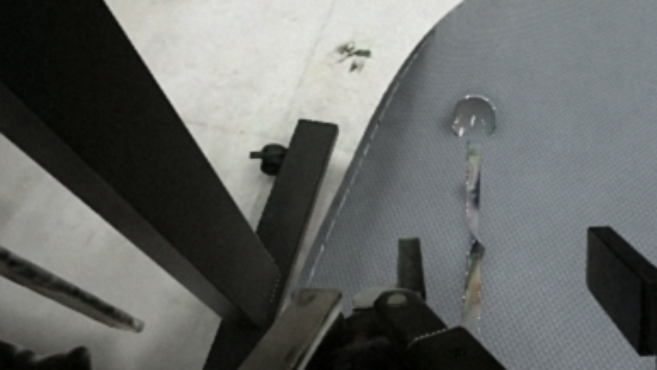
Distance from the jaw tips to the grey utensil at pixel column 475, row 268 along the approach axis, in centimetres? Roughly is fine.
6 centimetres
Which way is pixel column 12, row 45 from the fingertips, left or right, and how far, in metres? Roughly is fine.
left by 0.23 metres
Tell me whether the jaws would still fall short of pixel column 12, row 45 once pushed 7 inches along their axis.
no
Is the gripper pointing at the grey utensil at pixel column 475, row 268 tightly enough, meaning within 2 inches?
yes
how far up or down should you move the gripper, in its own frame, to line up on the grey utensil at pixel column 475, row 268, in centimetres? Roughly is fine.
down by 3 centimetres
